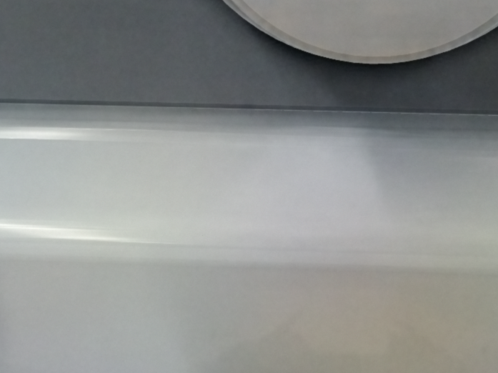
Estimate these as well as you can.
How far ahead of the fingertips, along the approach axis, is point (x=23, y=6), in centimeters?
Looks like 4.1 centimeters.

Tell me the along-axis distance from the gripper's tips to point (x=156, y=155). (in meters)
0.041 meters from the fingertips.

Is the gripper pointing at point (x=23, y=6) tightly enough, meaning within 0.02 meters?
no

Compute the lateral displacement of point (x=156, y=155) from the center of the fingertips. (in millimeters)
Best guess: 26 millimeters to the left.

